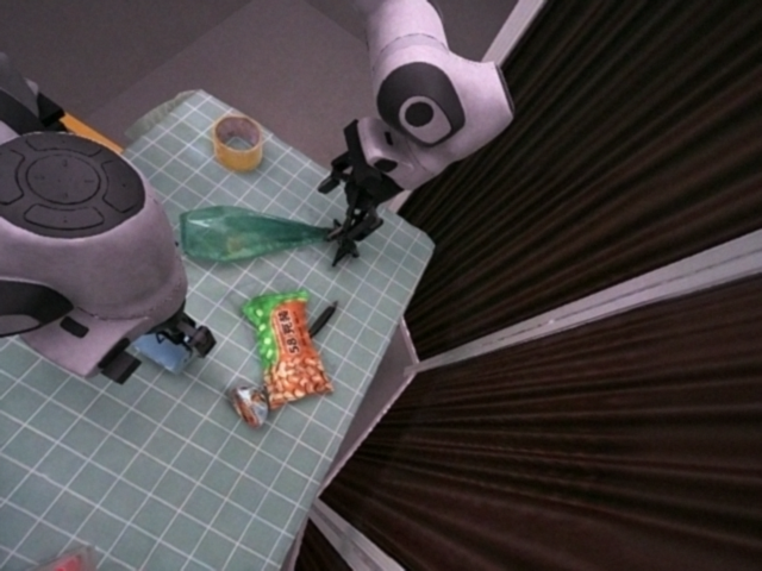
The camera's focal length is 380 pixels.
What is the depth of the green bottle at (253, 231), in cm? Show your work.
Real span ≈ 8.2 cm
Edge pixels: (253, 210), (253, 259)
Apparent span = 259 - 210 = 49 px
Distance = focal length × real span / apparent span = 380 × 8.2 / 49 = 63.6 cm
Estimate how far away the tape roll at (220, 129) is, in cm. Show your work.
Real span ≈ 10.4 cm
Edge pixels: (236, 115), (236, 171)
Apparent span = 171 - 115 = 56 px
Distance = focal length × real span / apparent span = 380 × 10.4 / 56 = 70.6 cm
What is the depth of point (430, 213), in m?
1.16
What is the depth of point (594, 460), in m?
0.44
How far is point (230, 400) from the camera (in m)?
0.61
